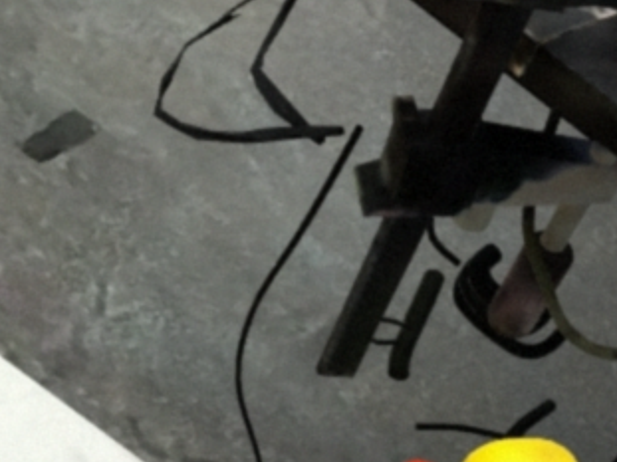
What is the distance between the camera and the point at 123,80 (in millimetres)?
1625

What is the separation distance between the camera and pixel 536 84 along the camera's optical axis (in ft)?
1.520

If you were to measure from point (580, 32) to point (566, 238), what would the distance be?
10.8cm

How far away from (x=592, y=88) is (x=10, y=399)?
265 millimetres

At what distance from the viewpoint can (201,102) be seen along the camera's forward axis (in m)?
1.633

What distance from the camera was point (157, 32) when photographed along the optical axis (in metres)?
1.702

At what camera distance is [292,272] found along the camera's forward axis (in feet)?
4.848

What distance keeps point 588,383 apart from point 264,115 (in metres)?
0.525

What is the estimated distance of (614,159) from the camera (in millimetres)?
509

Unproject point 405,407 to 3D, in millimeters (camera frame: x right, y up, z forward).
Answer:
(106, -192, 1387)

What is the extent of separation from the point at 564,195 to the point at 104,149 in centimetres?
107.7

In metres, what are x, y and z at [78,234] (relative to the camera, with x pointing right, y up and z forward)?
(-0.261, -0.004, 1.435)

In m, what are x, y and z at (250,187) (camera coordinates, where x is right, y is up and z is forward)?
(-0.070, 0.053, 1.553)

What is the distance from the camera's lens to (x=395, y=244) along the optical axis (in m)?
0.534

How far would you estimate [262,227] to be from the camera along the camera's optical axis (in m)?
1.514

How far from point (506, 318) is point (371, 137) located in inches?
43.52

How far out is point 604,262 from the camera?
161.9 cm
